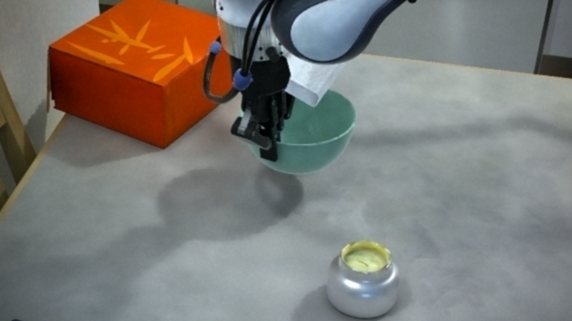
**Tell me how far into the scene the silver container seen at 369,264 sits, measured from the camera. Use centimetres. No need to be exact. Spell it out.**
one hundred nineteen centimetres

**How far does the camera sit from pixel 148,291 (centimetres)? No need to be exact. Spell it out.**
one hundred twenty-one centimetres

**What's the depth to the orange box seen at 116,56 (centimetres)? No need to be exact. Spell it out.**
one hundred forty-five centimetres

